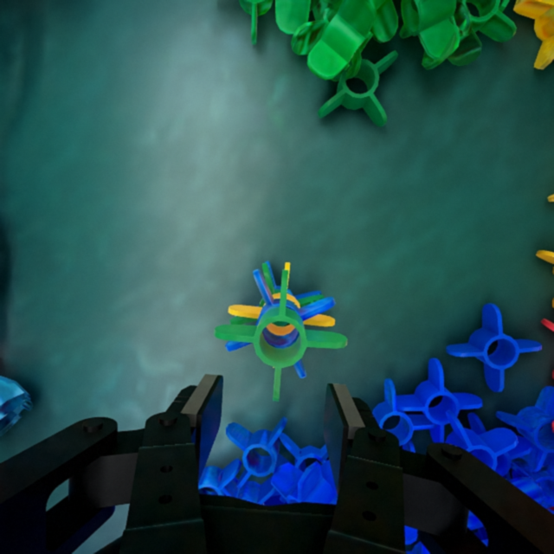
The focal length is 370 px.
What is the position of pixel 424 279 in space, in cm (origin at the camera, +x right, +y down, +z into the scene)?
(9.7, 0.1, 24.5)

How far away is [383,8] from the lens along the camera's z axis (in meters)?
0.205

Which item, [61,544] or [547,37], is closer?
[61,544]

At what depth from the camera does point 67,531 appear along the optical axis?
89 mm

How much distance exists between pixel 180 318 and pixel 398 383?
0.153 m

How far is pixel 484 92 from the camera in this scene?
0.233 metres

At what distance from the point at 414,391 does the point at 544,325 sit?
95mm

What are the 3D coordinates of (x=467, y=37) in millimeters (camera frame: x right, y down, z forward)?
(108, -136, 213)

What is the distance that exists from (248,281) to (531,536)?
0.639 ft

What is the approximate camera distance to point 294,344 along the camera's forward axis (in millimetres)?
169

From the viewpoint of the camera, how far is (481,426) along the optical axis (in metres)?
0.235

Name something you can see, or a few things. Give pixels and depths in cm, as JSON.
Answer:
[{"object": "blue connector", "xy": [456, 399], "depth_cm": 23.2}, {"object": "yellow connector", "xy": [248, 309], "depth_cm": 19.8}, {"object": "green connector", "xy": [279, 357], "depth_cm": 15.9}]

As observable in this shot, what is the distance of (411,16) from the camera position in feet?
0.687

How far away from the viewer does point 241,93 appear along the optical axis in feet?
0.775

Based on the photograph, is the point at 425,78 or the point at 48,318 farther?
the point at 48,318

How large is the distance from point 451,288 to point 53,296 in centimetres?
26.5

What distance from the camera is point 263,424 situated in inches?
10.14

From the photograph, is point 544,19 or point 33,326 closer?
point 544,19
